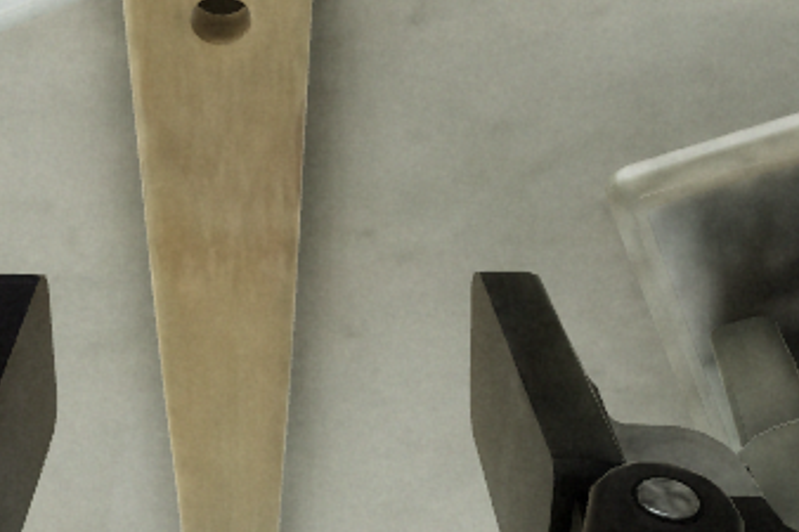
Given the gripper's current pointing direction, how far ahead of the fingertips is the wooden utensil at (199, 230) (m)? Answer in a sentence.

In the gripper's forward direction, the gap from the tips to the wooden utensil at (199, 230) measures 0.042 m.

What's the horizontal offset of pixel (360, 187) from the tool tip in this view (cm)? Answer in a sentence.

The side-to-side move that centers the gripper on pixel (360, 187) is 1.5 cm to the right.

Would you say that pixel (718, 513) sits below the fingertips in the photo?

Yes.

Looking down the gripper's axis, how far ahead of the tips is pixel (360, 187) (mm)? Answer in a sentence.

Only counting the approach direction, pixel (360, 187) is forward of the fingertip plane by 50 mm.

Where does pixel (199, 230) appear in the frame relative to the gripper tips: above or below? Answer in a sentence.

Pixel (199, 230) appears above the gripper tips in the frame.

